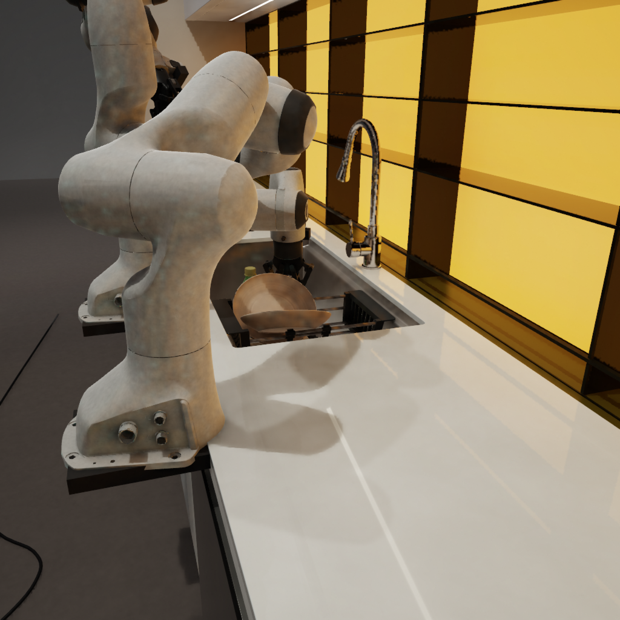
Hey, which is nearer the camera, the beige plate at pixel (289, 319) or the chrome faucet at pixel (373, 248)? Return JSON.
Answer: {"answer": "beige plate"}
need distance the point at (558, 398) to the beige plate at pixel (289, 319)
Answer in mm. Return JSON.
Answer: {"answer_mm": 525}
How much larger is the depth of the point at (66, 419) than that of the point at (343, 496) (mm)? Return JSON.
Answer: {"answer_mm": 1668}
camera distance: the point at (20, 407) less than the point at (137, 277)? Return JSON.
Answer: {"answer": false}
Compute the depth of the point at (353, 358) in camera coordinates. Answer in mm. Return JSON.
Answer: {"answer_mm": 1019}
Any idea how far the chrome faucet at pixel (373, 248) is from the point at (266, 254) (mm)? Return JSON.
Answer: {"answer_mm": 462}
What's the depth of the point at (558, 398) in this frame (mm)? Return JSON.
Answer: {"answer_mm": 897}
